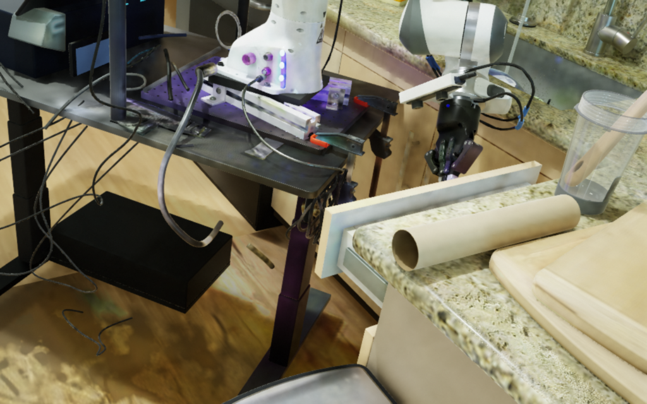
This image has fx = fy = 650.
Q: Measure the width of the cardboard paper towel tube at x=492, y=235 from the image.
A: Approximately 0.05 m.
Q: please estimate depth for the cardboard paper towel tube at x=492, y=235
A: It's about 0.79 m away.
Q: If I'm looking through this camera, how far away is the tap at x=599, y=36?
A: 1.70 m from the camera.
